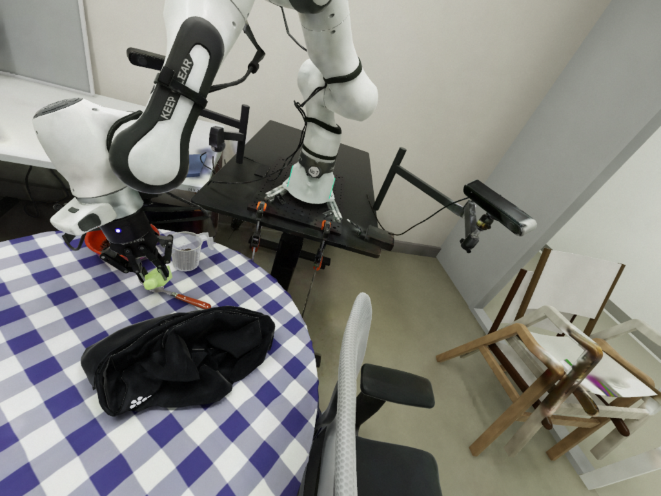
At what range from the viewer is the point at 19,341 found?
560 mm

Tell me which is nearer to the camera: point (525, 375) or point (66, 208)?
point (66, 208)

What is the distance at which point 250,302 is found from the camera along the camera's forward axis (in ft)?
2.602

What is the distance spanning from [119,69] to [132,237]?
1486 mm

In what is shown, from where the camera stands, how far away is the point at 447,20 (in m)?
1.570

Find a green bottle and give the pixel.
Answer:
(152, 283)

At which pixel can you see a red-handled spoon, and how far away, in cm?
(197, 301), 73.1 cm

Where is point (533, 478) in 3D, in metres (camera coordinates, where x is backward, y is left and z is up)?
(-1.417, -1.006, -1.144)

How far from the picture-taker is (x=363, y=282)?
7.103 ft

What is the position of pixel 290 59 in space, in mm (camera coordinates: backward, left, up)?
(-1564, 221, 1030)

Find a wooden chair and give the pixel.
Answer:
(570, 292)

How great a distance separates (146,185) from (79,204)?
0.516 ft

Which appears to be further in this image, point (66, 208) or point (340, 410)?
point (66, 208)

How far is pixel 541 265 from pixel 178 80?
1.541m

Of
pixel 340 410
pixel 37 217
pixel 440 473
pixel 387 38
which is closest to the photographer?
pixel 340 410

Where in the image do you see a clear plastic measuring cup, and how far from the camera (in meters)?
[185,263], 0.784 meters

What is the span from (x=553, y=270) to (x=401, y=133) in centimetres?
120.6

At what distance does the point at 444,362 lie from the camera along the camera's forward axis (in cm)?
181.0

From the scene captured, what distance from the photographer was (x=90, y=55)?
4.641ft

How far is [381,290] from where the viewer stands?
2157 mm

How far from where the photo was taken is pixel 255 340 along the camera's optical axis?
629mm
